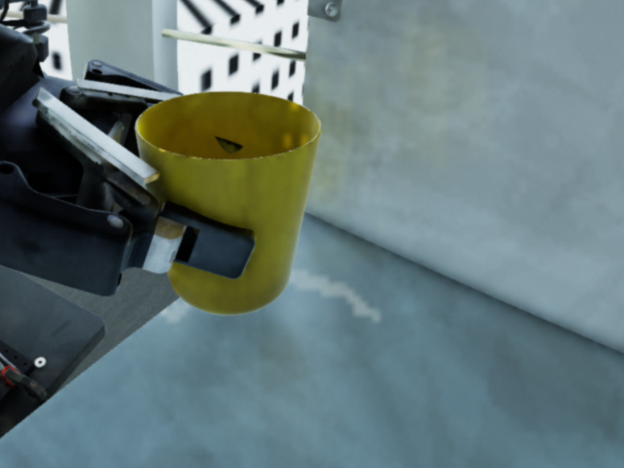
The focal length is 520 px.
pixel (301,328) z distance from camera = 254 mm
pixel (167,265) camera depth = 183 mm
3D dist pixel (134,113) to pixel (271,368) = 131 mm
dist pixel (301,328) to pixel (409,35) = 151 mm
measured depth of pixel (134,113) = 225 mm
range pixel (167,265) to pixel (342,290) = 117 mm
